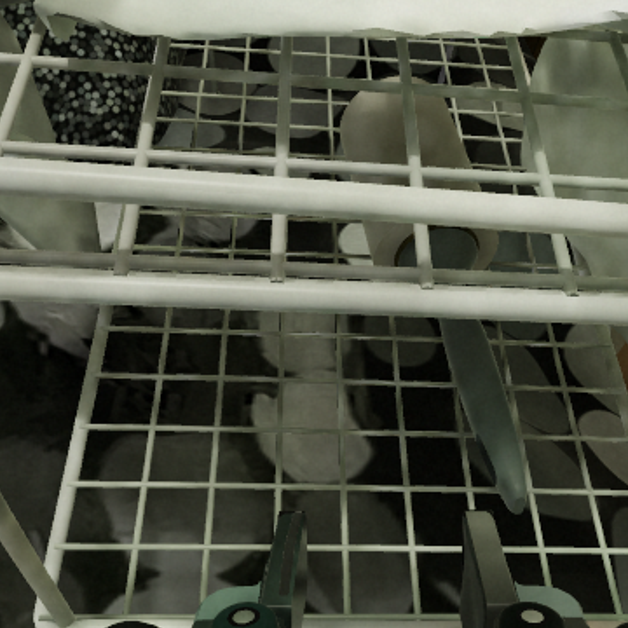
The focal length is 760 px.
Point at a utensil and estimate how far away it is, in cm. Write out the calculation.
Position in the image: (494, 403)
Edges: (467, 419), (509, 405)
Size in the image = √((509 − 467)² + (419 − 405)²) = 44 px
Actual size ≈ 1.7 cm
Depth = focal length × actual size / size in the image = 760 × 1.7 / 44 = 29.4 cm
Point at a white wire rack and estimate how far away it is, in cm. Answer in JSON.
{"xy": [396, 623], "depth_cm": 26.7}
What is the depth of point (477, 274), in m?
0.139
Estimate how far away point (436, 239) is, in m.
0.346
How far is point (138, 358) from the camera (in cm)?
51.7
